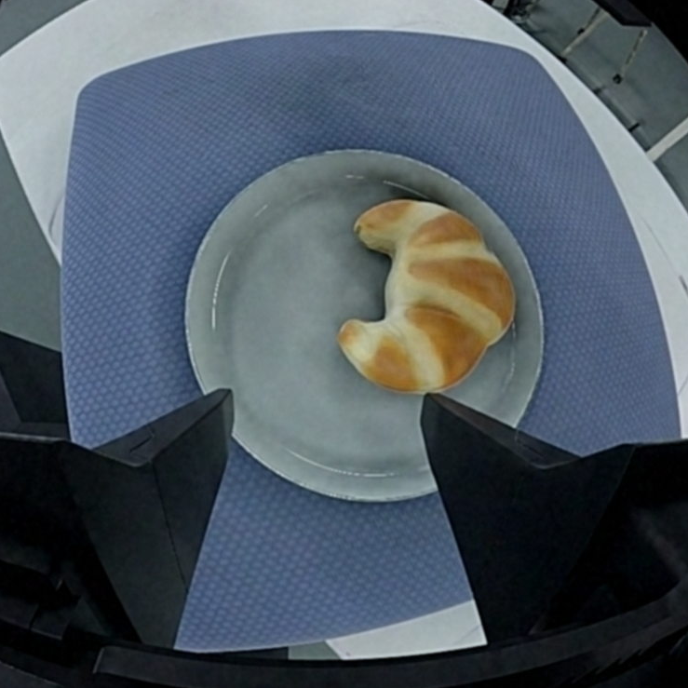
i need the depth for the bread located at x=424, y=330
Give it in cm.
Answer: 17.1
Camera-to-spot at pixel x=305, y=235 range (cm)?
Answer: 20.8
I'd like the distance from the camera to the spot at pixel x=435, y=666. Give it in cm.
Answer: 2.6
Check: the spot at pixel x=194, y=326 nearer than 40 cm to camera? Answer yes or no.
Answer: yes
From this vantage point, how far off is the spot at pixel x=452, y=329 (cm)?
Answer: 17.1
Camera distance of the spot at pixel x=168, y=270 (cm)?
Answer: 19.9
